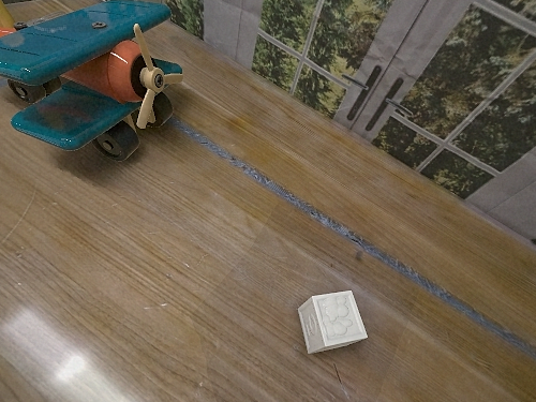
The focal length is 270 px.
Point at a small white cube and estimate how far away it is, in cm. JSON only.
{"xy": [317, 321], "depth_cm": 30.0}
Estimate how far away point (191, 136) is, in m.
0.480
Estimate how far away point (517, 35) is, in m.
0.393
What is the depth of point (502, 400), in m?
0.362
